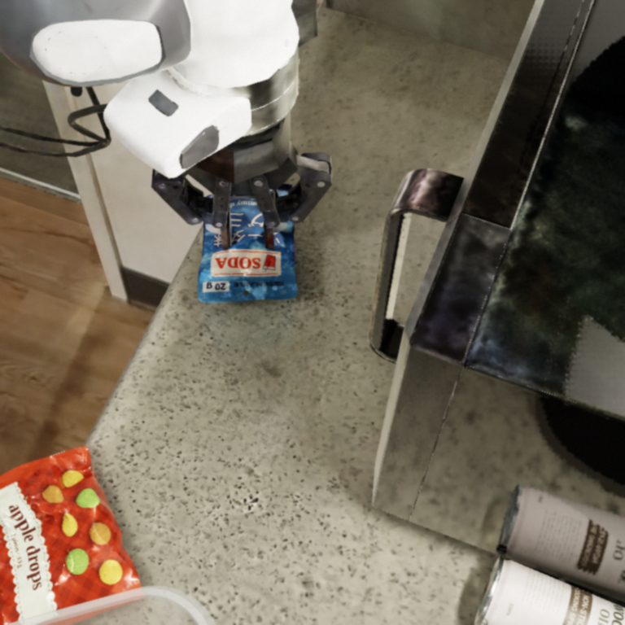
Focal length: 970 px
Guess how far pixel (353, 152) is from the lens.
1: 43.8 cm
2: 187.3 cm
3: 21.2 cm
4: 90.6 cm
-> 4: 90.6 cm
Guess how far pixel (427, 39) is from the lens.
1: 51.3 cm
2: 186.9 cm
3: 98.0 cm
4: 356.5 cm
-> 3: 98.0 cm
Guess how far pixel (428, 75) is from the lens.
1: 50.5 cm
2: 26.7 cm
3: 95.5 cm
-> 3: 95.5 cm
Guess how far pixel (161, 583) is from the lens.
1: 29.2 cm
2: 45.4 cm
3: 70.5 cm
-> 3: 70.5 cm
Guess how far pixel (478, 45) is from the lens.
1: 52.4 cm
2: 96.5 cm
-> 2: 96.5 cm
